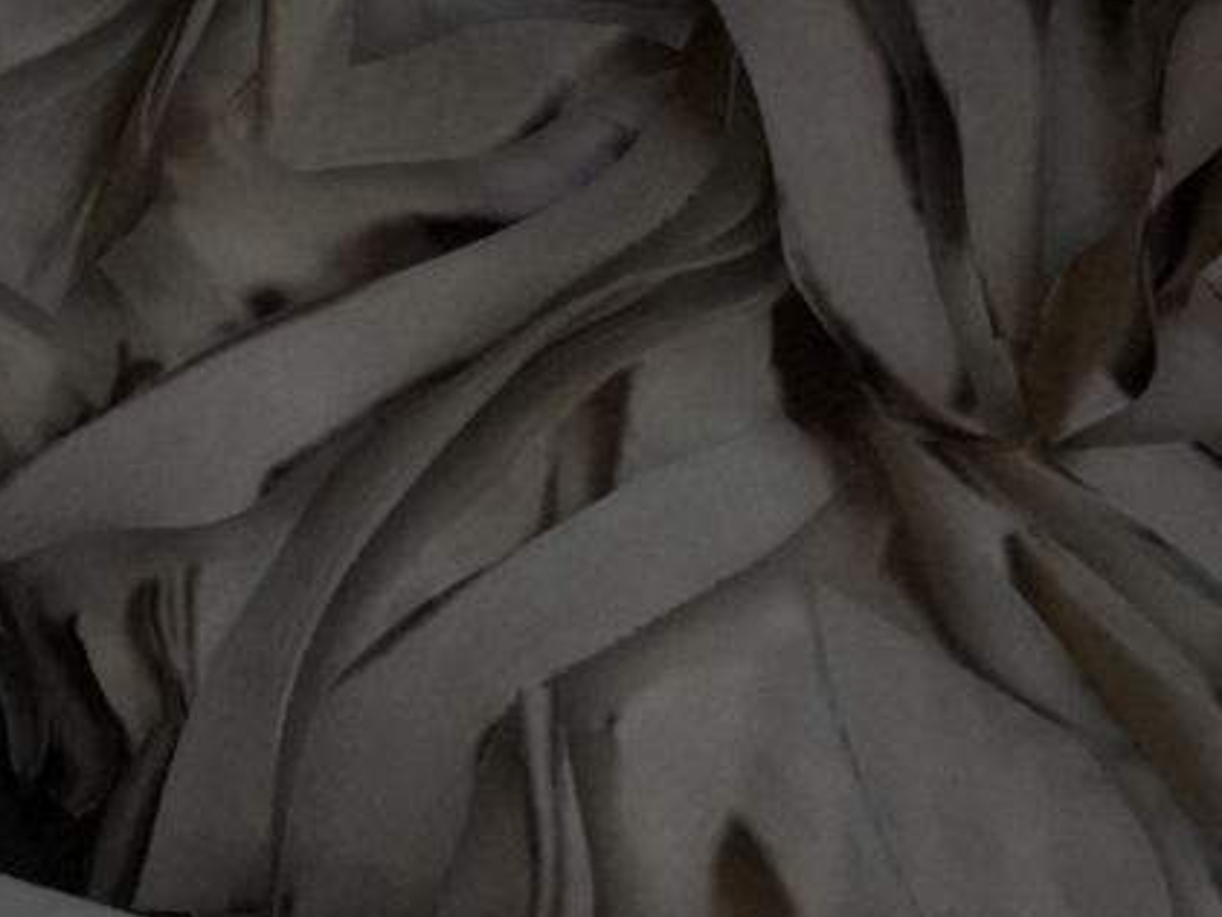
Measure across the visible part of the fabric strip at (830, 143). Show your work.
True size ~ 2.9 cm
Edge pixels: (772, 170), (911, 107)
Apparent size = sqrt((911 - 772)**2 + (170 - 107)**2) = 153 px
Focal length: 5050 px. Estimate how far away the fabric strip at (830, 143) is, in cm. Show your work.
Distance from the camera = focal length * true size / apparent size = 5050 * 2.9 / 153 = 95.7 cm
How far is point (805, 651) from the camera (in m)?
0.929
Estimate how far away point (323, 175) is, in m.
0.973
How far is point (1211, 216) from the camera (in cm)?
92.8
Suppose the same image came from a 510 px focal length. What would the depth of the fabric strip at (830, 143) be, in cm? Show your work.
Distance from the camera = focal length * true size / apparent size = 510 * 2.9 / 153 = 9.7 cm
